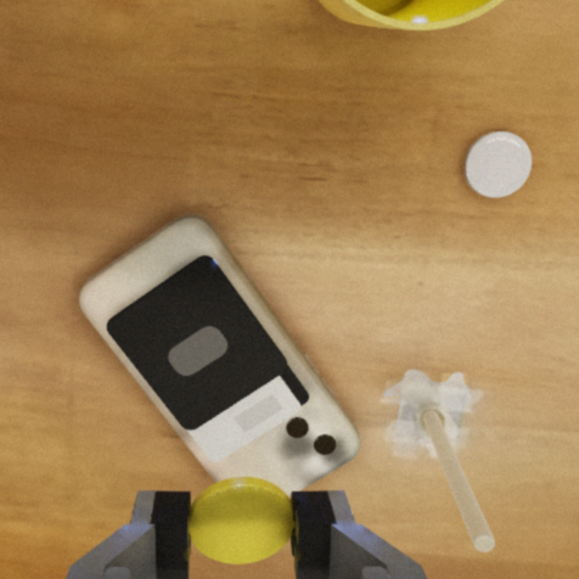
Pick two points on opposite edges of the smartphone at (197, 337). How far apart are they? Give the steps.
True size ≈ 14.5 cm
Opposite edges: (132, 246), (305, 487)
Apparent size = √((305 - 132)² + (487 - 246)²) = 297 px
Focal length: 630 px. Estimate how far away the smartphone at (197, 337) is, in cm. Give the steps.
Depth = focal length · true size / apparent size = 630 · 14.5 / 297 = 30.8 cm
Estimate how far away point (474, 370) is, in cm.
30.7
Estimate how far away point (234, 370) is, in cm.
29.2
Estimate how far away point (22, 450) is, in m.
0.320
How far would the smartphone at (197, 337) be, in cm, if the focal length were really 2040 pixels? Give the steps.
Depth = focal length · true size / apparent size = 2040 · 14.5 / 297 = 99.6 cm
